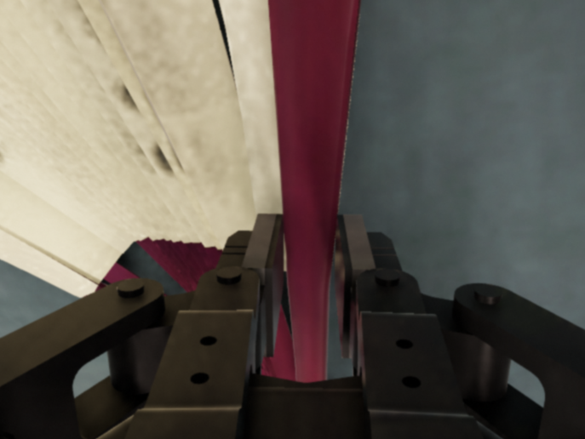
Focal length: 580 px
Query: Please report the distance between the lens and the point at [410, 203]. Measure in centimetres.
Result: Close to 20.0 cm.
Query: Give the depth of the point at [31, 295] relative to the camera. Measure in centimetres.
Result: Approximately 26.1 cm.
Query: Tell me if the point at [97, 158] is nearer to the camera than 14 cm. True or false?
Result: False
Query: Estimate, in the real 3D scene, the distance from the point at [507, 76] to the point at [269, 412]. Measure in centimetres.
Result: The distance is about 13.2 cm.
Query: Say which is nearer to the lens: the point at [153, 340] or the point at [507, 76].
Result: The point at [153, 340] is closer.
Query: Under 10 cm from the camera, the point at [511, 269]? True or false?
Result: False
